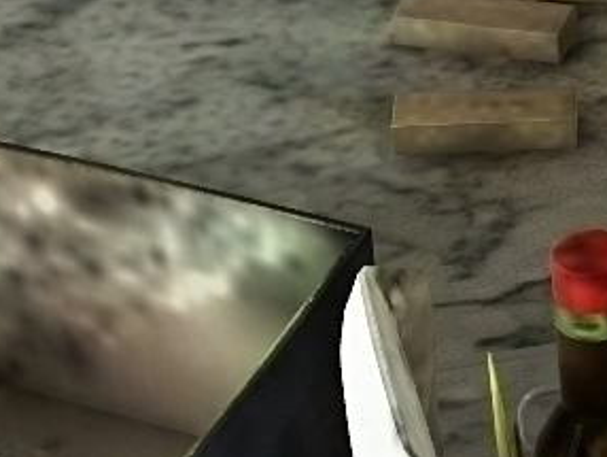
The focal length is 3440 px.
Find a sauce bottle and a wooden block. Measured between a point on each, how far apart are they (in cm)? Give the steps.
Sauce bottle: pixel (593, 300), depth ≈ 104.9 cm
Wooden block: pixel (429, 7), depth ≈ 148.7 cm
Offset across the image ≈ 12.4 cm
Depth offset = 148.7 - 104.9 = 43.8 cm
Total distance = sqrt(offset across the image^2 + depth offset^2) = sqrt(12.4^2 + 43.8^2) = 45.5 cm
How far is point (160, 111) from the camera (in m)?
1.462
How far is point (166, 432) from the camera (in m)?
1.279
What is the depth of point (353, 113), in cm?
145.1
